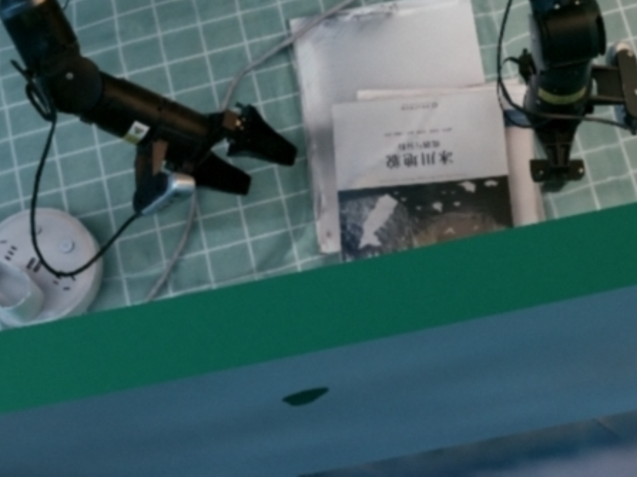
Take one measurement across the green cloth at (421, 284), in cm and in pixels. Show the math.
Real size ~ 5.6 cm
Opposite edges: (414, 247), (430, 327)
Size in pixels = sqrt((430 - 414)**2 + (327 - 247)**2) = 82 px
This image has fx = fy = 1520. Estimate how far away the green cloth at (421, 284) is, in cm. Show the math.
Depth = focal length * real size / size in pixels = 1520 * 5.6 / 82 = 103.8 cm
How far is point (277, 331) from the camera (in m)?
1.017
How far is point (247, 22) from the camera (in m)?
1.772
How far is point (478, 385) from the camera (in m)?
1.327
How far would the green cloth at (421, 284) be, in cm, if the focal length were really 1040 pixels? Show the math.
Depth = focal length * real size / size in pixels = 1040 * 5.6 / 82 = 71.0 cm
